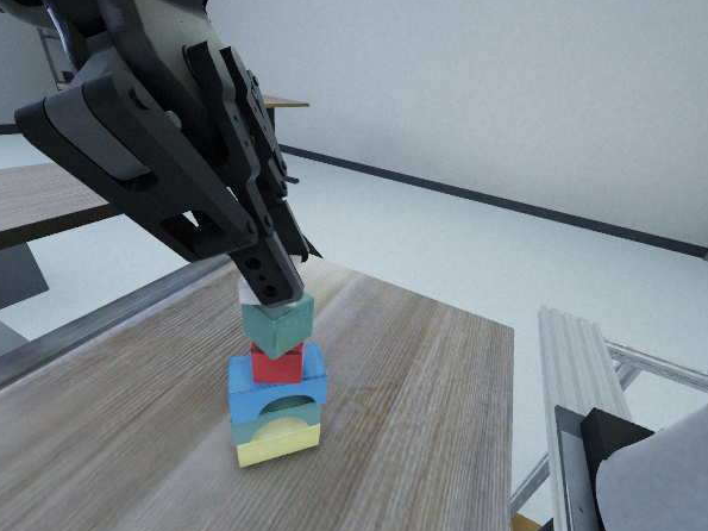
the blue rectangular block seen at [314, 380] depth estimate: 7.9 in
the red cube seen at [264, 372] depth estimate: 7.3 in
the surface at [249, 326] depth estimate: 6.9 in
the green cube seen at [271, 333] depth estimate: 6.3 in
